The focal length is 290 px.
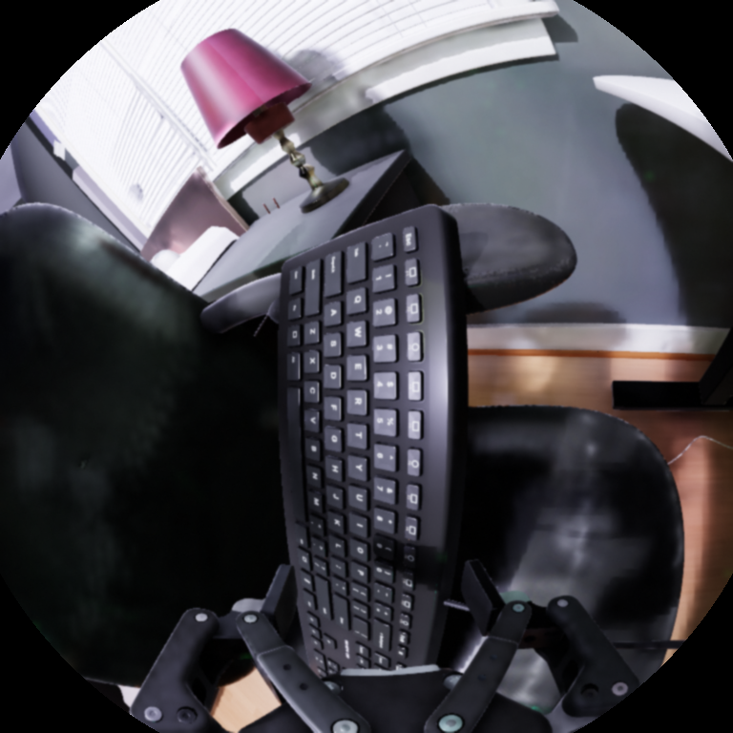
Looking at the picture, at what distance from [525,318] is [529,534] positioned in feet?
2.186

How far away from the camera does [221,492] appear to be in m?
0.268

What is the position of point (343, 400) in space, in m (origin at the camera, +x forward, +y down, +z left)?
(0.168, 0.020, 0.014)

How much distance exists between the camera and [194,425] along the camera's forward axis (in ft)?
0.859

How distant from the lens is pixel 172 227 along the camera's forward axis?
2.569 ft

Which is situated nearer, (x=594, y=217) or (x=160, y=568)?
(x=160, y=568)

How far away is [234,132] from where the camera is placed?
14.96 inches

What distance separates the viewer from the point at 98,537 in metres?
0.151

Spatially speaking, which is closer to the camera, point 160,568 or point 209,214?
point 160,568

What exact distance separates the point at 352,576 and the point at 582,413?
281 millimetres

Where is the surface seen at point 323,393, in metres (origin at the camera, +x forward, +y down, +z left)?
(0.180, 0.017, 0.027)

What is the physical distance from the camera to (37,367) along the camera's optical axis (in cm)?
13.8

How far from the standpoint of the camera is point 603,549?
0.159 m

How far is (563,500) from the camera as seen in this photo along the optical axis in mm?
209

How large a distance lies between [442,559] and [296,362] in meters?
0.153

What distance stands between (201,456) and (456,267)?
0.289 meters

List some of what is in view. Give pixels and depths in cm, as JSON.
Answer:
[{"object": "black keyboard", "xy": [343, 505], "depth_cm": 16.5}, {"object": "bedside lamp", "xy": [255, 85], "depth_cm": 24.5}]

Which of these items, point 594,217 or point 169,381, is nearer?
point 169,381
